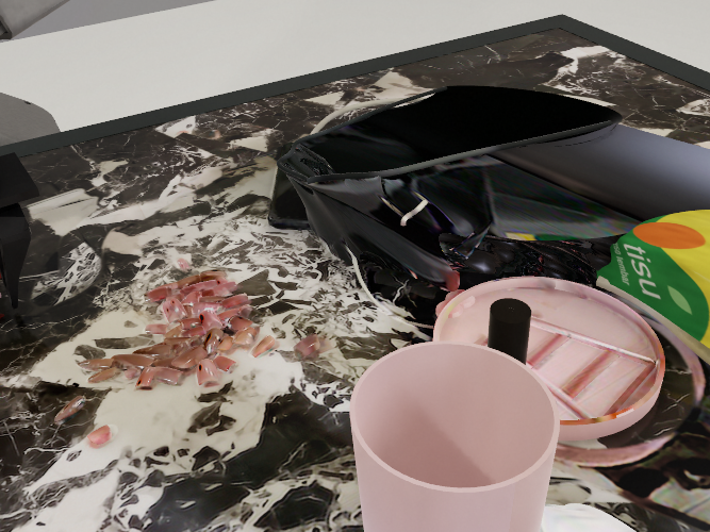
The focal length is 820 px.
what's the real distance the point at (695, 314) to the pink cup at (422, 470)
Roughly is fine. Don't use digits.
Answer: nine inches
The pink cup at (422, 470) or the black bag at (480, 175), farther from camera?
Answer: the black bag
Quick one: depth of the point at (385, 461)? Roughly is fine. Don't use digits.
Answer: fifteen inches
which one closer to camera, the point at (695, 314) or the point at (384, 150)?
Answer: the point at (695, 314)
